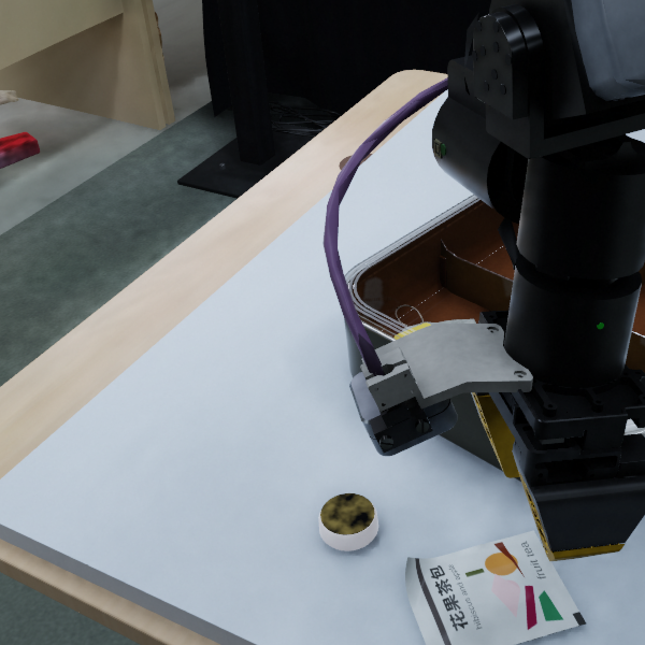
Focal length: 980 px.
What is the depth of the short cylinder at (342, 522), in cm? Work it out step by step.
Physical size ≈ 3.5 cm
Endpoints: (319, 524), (378, 520)
Size in the image = √((378 - 319)² + (524 - 520)²) = 59 px
Distance = focal length × physical size / size in the image = 980 × 3.5 / 59 = 58.1 cm
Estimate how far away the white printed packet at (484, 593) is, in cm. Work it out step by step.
Physical size ≈ 8.6 cm
Endpoints: (415, 615), (556, 572)
Size in the image = √((556 - 415)² + (615 - 572)²) = 147 px
Distance = focal length × physical size / size in the image = 980 × 8.6 / 147 = 57.3 cm
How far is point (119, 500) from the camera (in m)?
0.629
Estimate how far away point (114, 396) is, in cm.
71.5
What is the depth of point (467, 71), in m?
0.463
